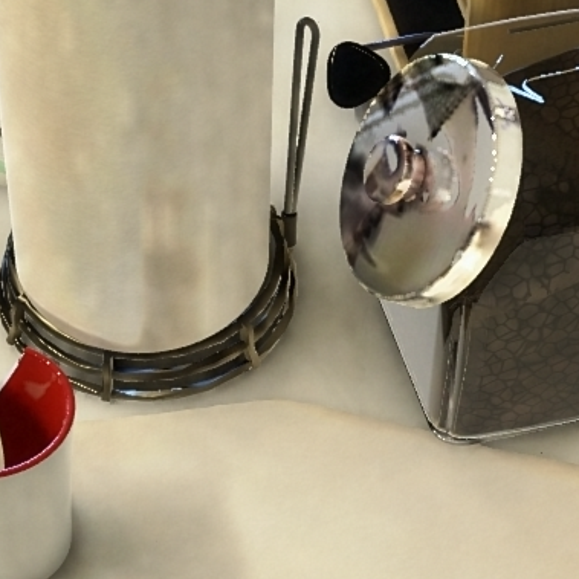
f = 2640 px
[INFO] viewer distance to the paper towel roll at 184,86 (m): 1.28
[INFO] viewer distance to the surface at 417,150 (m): 1.35
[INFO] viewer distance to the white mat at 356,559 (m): 1.36
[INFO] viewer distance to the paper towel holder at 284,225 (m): 1.49
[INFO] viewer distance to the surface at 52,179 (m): 1.33
